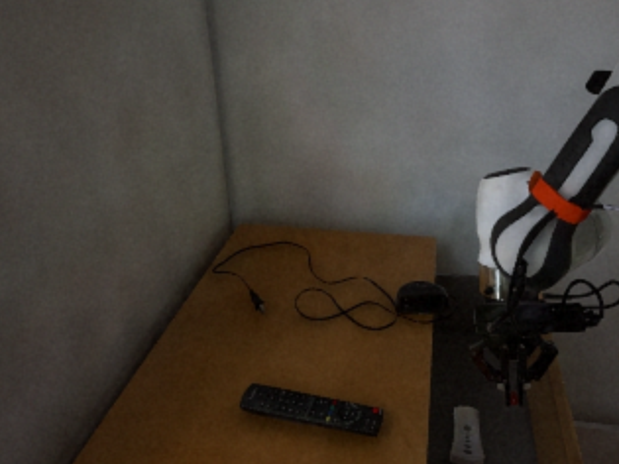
Measured point to point, the black digital clock at (419, 303) and pixel (337, 240) are 32.2 cm apart.
The black digital clock at (419, 303) sits 106.1 cm from the camera.
The depth of the black remote control at (319, 411) is 83.8 cm.
